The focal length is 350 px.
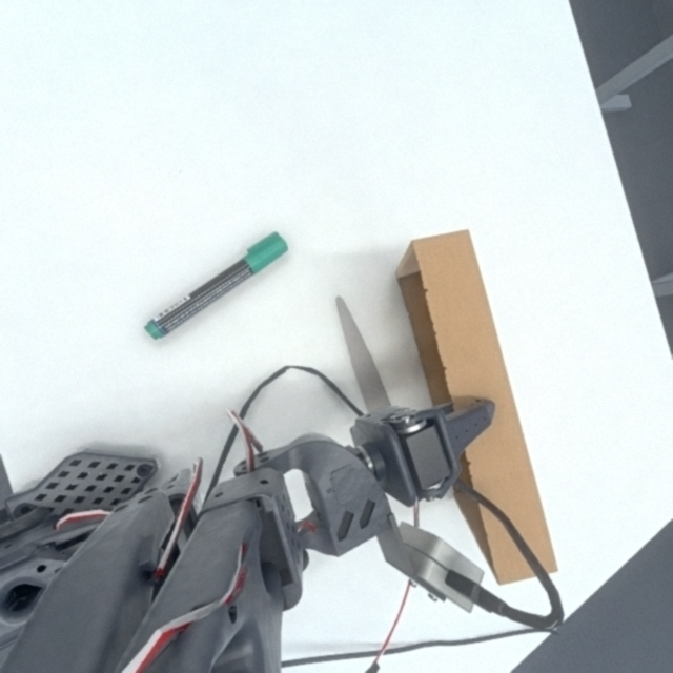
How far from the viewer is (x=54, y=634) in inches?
3.52

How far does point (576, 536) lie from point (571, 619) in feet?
4.873

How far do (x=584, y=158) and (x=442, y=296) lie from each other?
455 mm

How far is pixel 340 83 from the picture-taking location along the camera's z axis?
1.197 feet

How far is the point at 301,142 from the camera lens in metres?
0.342

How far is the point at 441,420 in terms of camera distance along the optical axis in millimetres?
199

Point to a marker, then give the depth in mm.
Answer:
(178,317), 270 mm

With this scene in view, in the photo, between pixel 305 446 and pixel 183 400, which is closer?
pixel 305 446

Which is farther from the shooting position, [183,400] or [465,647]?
[465,647]

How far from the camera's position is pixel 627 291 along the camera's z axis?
51.7cm

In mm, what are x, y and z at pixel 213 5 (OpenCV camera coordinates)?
(-114, -308, 322)

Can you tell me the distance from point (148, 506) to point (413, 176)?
15.29 inches

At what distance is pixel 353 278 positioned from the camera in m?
0.349

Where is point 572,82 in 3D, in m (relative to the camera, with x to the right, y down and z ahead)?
(0.353, -0.380, 0.516)

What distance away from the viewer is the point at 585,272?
1.591 ft

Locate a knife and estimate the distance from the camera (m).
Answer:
(378, 399), 0.343 m

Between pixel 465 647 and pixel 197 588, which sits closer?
pixel 197 588

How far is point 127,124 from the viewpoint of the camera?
0.285m

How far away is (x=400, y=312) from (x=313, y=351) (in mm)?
105
